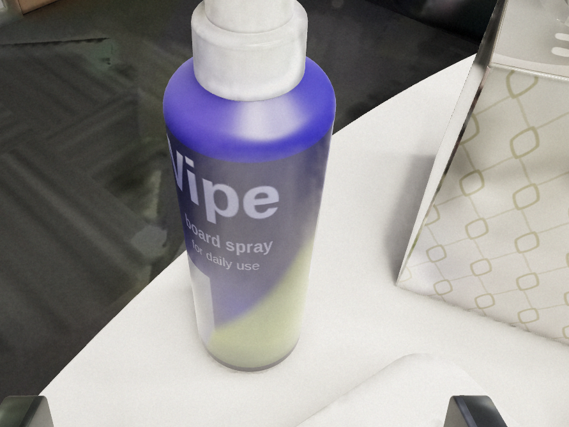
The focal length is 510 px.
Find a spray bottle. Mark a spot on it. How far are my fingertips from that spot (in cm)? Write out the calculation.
Where the fingertips would meet: at (248, 395), depth ≈ 10.7 cm
Spray bottle: at (230, 172), depth ≈ 13.7 cm
Forward = object depth - fingertip depth = 13.7 - 10.7 = 3.0 cm
Right of the fingertips ≈ -0.5 cm
Down from the fingertips ≈ -5.1 cm
Straight-line distance = √(forward² + right² + down²) = √(3.0² + (-0.5)² + (-5.1)²) = 5.9 cm
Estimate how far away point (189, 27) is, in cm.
183.0
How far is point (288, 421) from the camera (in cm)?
22.2
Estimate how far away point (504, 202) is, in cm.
19.9
